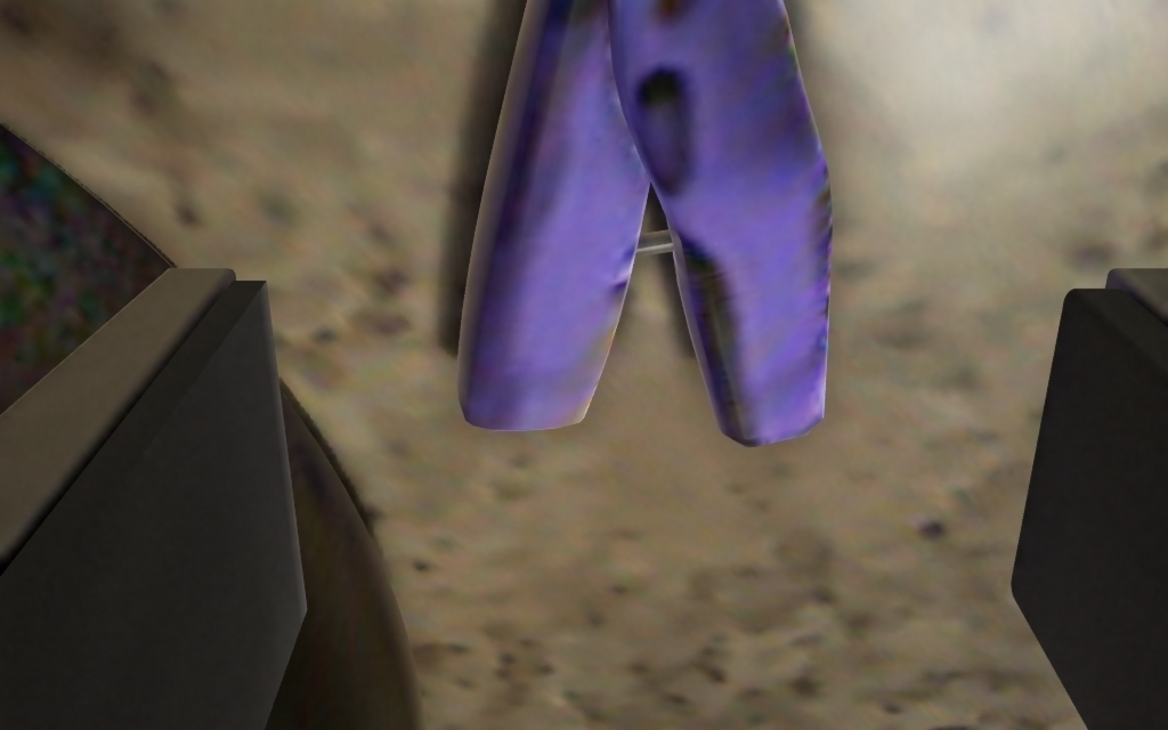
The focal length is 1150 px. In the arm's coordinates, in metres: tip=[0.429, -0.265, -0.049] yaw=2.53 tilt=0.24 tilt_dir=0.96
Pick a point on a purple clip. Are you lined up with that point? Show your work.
Purple clip: at (549, 240)
Spot straight below the gripper: (644, 171)
Gap right in the image ≈ -0.009 m
Gap up in the image ≈ -0.006 m
Image right, in the arm's axes = (cos(yaw), sin(yaw)) = (cos(2.53), sin(2.53)) = (-0.819, 0.574)
Image up, in the arm's axes = (-sin(yaw), cos(yaw)) = (-0.574, -0.819)
Move = gap right * image right + gap up * image up = -0.009 * (-0.819, 0.574) + (-0.006) * (-0.574, -0.819) = (0.011, 0.000) m
New position = tip + move = (0.429, -0.265) + (0.011, 0.000) = (0.440, -0.265) m
Distance to move = sqrt(0.011^2 + 0.000^2) = 0.011 m
Lined up (within 0.02 m)? 0.011 < 0.02, so yes
